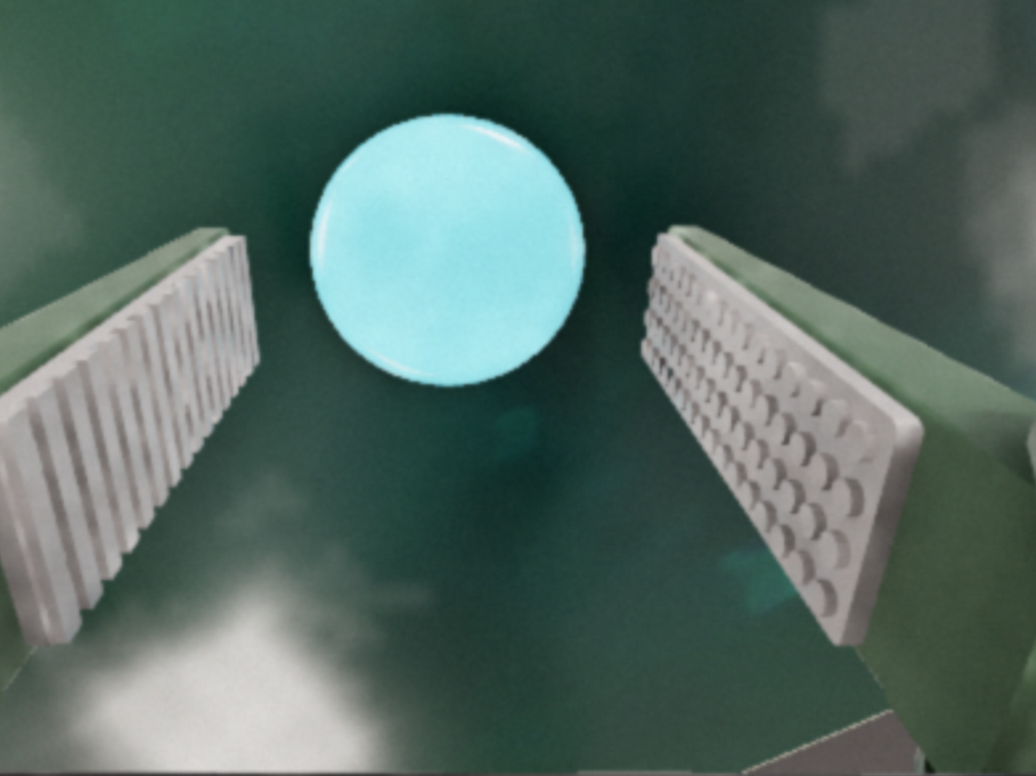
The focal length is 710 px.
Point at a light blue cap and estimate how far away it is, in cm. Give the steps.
Location: (449, 297)
Opposite edges: (310, 248), (582, 248)
Apparent size = 582 - 310 = 272 px
Real size ≈ 5.1 cm
Distance = focal length × real size / apparent size = 710 × 5.1 / 272 = 13.3 cm
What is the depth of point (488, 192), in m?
0.129
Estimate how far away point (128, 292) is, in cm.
8.1
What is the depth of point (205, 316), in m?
0.096
